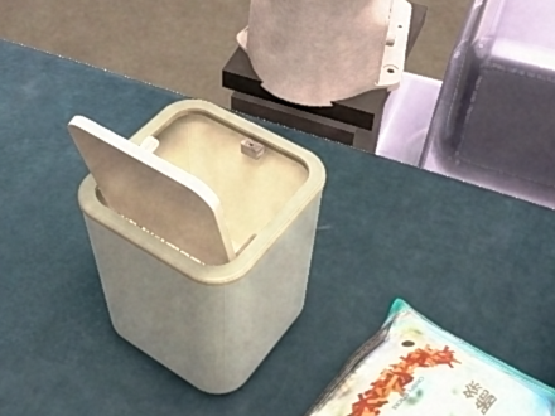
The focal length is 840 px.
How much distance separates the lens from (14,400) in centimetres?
65.5

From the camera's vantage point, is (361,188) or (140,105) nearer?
(361,188)

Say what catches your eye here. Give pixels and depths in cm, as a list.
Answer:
- lidded container [232,269]: 54.4 cm

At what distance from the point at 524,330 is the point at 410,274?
0.10 m

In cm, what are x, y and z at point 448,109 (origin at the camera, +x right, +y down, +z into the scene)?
(21.0, -12.3, 105.9)

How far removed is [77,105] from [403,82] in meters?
0.74

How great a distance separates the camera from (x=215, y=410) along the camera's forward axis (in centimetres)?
66.1

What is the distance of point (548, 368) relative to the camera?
0.70 meters

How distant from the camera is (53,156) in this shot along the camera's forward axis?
32.75 inches

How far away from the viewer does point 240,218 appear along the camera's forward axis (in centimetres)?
72.4

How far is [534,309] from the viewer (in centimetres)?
74.1

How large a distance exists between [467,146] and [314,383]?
457mm

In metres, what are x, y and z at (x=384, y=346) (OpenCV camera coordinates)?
(0.082, 0.107, 0.672)

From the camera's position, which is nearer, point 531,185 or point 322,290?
point 322,290

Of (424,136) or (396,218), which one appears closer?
(396,218)

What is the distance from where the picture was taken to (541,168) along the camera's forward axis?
101.8 centimetres

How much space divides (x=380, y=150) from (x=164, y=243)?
2.793ft

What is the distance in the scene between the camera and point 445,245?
30.80 inches
